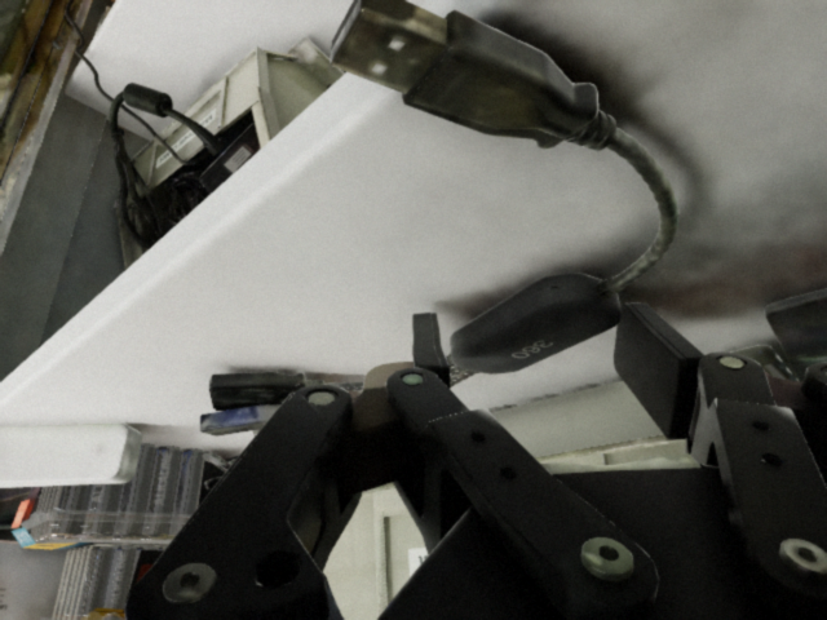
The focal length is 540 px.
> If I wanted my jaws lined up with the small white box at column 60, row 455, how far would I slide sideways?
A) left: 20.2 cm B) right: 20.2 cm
A)
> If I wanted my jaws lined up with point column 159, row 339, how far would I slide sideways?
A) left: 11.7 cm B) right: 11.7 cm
A)
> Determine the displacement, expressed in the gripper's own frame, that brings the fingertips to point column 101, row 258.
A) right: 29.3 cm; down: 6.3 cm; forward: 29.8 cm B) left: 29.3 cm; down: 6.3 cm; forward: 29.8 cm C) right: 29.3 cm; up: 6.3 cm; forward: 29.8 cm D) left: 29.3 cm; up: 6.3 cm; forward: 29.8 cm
B)
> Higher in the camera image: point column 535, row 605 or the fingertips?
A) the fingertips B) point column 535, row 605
A)
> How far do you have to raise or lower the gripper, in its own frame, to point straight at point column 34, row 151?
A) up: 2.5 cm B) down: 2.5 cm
A)
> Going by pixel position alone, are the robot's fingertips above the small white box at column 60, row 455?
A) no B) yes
B)
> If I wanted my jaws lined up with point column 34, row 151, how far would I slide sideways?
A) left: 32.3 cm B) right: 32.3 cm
A)
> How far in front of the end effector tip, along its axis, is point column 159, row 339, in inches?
0.5 in
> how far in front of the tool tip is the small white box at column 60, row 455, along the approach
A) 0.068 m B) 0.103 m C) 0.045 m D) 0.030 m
A)
